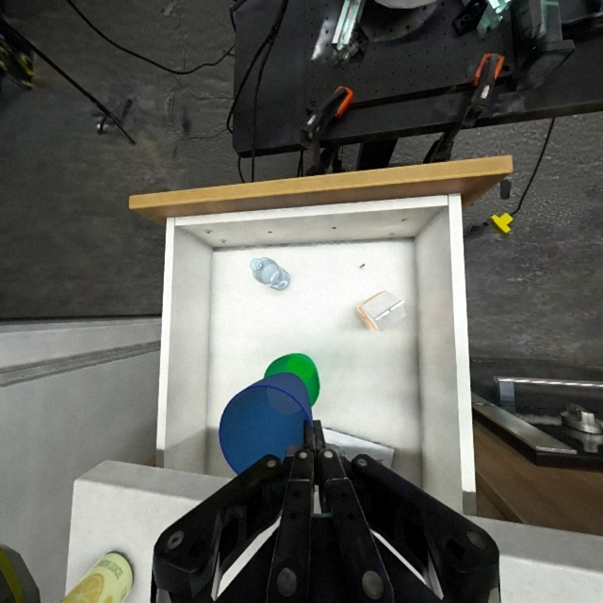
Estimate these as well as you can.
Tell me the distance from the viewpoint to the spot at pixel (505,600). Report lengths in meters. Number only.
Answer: 0.14
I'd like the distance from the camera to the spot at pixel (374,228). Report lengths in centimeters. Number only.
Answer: 29
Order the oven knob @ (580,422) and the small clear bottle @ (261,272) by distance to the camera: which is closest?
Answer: small clear bottle
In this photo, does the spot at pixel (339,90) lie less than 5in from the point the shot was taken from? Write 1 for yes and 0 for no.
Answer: 0
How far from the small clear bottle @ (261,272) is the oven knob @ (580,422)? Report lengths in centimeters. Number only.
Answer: 53
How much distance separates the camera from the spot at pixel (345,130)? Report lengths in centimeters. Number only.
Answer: 32
